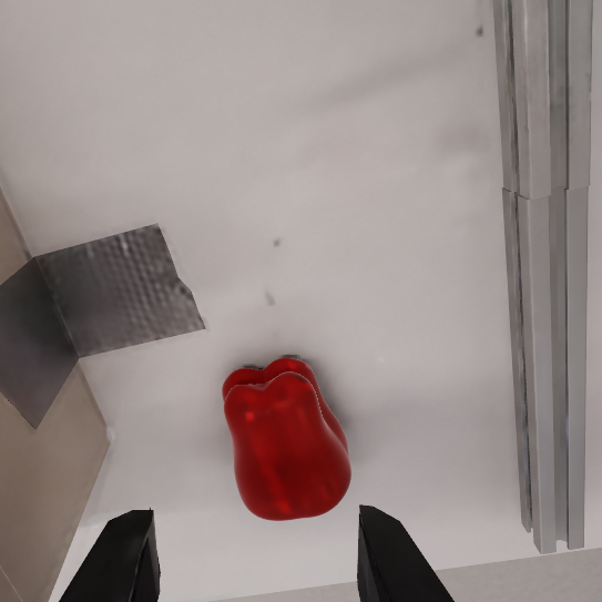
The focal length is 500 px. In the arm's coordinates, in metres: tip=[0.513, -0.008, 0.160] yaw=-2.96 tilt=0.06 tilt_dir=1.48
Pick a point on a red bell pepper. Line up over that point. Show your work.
Red bell pepper: at (273, 445)
Going straight down, the gripper lands at: (252, 357)
Gap right in the picture ≈ 0.008 m
Gap up in the picture ≈ -0.019 m
Picture right, in the arm's axes = (cos(yaw), sin(yaw)) = (cos(-2.96), sin(-2.96)) = (-0.984, -0.181)
Picture up, in the arm's axes = (-sin(yaw), cos(yaw)) = (0.181, -0.984)
Move = gap right * picture right + gap up * picture up = 0.008 * (-0.984, -0.181) + (-0.019) * (0.181, -0.984) = (-0.011, 0.017) m
Target = tip + move = (0.513, -0.008) + (-0.011, 0.017) = (0.502, 0.009) m
Distance to move = sqrt((-0.011)^2 + 0.017^2) = 0.02025 m
Lined up to begin with (within 0.02 m)? 0.02025 >= 0.02, so no
